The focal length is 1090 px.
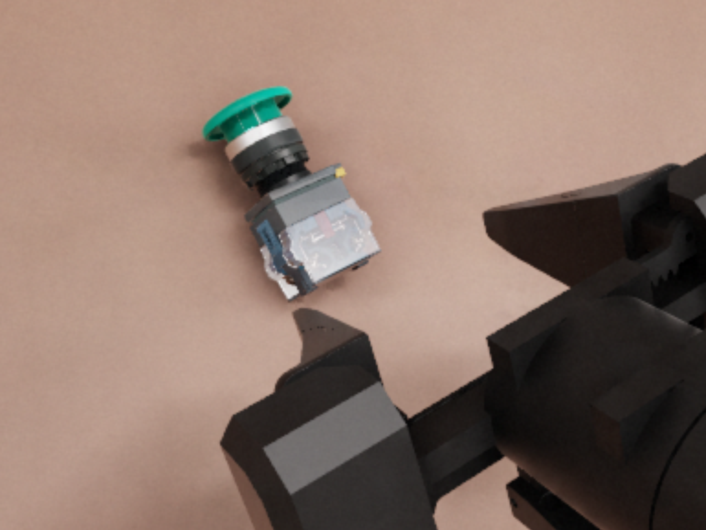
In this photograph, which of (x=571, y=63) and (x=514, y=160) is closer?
(x=514, y=160)

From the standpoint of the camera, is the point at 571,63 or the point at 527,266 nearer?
the point at 527,266

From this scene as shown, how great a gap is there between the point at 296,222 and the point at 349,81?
9.7cm

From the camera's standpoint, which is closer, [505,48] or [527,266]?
[527,266]

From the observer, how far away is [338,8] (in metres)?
0.50

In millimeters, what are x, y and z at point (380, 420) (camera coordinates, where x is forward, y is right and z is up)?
(269, 7, -38)

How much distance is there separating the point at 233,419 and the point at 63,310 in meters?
0.15

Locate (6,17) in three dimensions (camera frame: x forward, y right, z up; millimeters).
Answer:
(436, -134, 96)

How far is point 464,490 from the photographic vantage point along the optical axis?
1.453ft

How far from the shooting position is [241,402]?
419 mm

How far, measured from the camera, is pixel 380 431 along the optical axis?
0.878 ft

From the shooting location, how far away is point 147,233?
428 mm

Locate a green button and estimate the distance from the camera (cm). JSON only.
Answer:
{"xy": [321, 235], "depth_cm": 42.2}

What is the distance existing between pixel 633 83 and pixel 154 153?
0.844ft

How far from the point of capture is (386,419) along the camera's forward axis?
0.27m

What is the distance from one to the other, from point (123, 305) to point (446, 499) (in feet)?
0.49

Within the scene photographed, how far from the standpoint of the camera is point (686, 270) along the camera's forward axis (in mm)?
325

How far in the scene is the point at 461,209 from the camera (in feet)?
1.60
